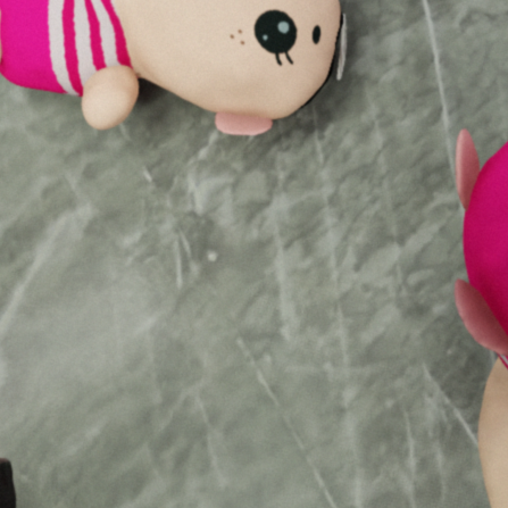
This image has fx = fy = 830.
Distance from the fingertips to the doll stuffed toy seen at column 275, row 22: 28.5 cm.
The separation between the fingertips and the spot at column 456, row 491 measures 33.6 cm.
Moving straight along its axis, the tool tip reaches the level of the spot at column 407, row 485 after 23.0 cm.
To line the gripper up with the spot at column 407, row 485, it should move 4.5 cm right and 23.0 cm down.
